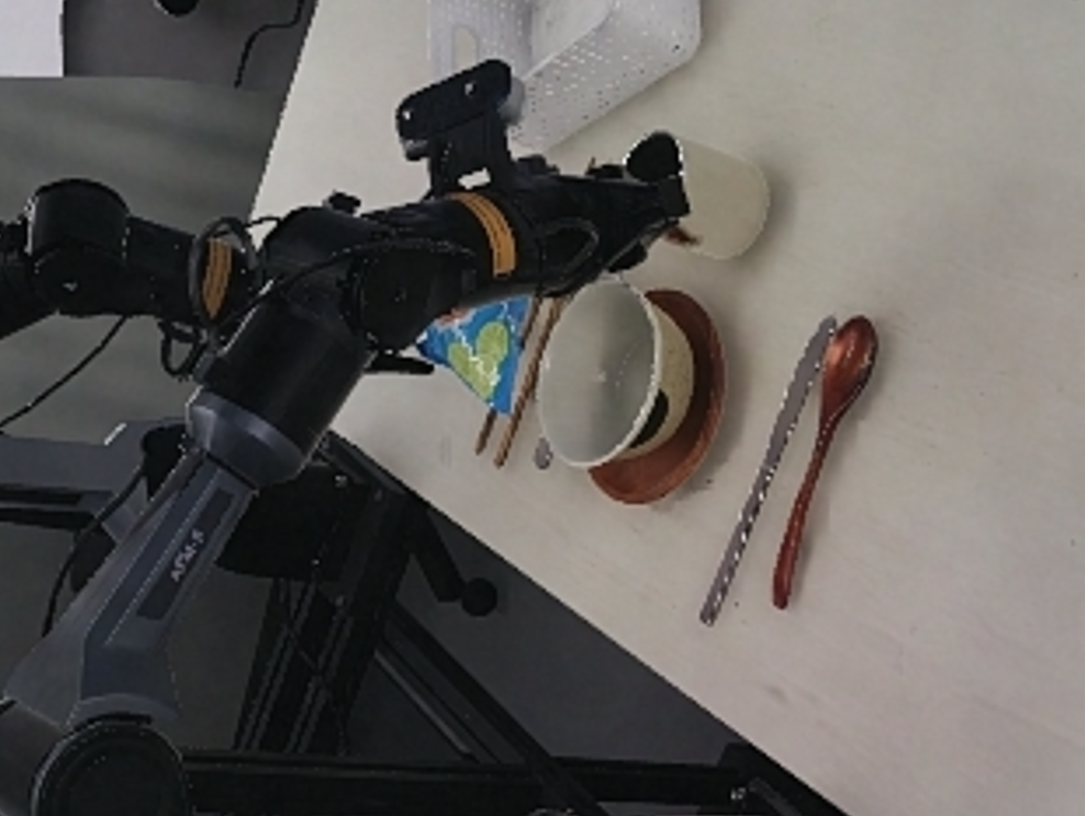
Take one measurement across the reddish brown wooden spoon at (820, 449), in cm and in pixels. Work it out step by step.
Actual size ≈ 17.5 cm
Opposite edges: (773, 591), (864, 318)
Size in pixels = sqrt((864 - 773)^2 + (591 - 318)^2) = 288 px
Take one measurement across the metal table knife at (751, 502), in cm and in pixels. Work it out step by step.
Actual size ≈ 21.1 cm
Opposite edges: (703, 622), (828, 315)
Size in pixels = sqrt((828 - 703)^2 + (622 - 315)^2) = 331 px
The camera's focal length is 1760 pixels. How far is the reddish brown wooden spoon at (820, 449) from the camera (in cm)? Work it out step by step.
Distance = focal length * actual size / size in pixels = 1760 * 17.5 / 288 = 106.9 cm
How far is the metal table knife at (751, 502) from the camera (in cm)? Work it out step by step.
Distance = focal length * actual size / size in pixels = 1760 * 21.1 / 331 = 112.2 cm
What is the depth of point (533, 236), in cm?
86.7
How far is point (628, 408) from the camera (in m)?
1.19
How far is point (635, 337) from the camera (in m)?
1.20
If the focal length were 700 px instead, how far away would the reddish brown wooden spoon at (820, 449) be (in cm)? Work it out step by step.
Distance = focal length * actual size / size in pixels = 700 * 17.5 / 288 = 42.5 cm
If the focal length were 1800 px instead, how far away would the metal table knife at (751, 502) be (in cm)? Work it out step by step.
Distance = focal length * actual size / size in pixels = 1800 * 21.1 / 331 = 114.7 cm
